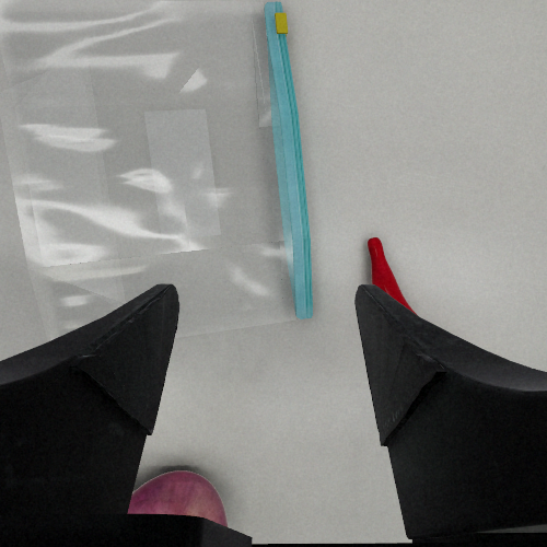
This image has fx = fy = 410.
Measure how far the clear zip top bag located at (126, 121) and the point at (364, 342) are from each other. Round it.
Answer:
About 21 centimetres.
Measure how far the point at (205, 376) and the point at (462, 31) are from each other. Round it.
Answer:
About 35 centimetres.
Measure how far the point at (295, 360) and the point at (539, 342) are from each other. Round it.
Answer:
About 23 centimetres.
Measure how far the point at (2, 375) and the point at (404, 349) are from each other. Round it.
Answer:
About 8 centimetres.
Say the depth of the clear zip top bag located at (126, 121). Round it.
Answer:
The camera is 27 centimetres from the clear zip top bag located at (126, 121).
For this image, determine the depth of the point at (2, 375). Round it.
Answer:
About 7 centimetres from the camera.
